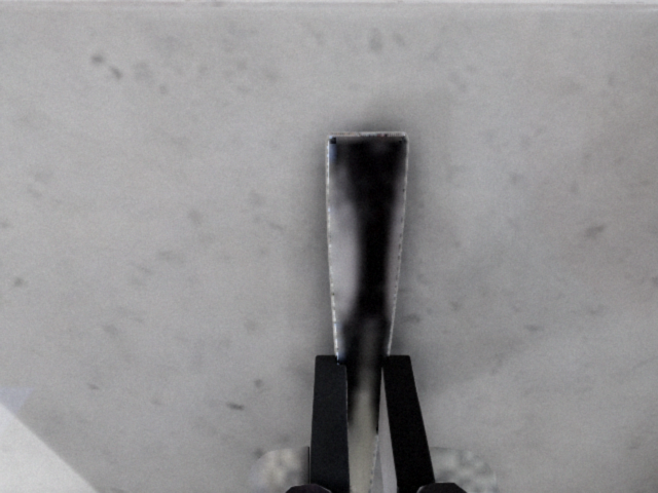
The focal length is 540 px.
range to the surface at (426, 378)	14 cm
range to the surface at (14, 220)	12 cm
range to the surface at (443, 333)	13 cm
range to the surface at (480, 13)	10 cm
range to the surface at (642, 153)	11 cm
